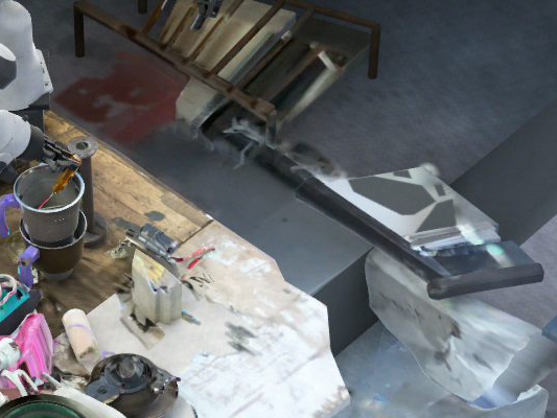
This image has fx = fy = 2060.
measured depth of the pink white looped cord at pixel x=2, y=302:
4.28 m
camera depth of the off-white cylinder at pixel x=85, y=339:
4.31 m
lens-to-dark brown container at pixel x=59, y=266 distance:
4.40 m
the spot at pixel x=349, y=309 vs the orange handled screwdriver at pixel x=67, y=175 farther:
The spot at pixel x=349, y=309
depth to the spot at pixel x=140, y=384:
4.16 m
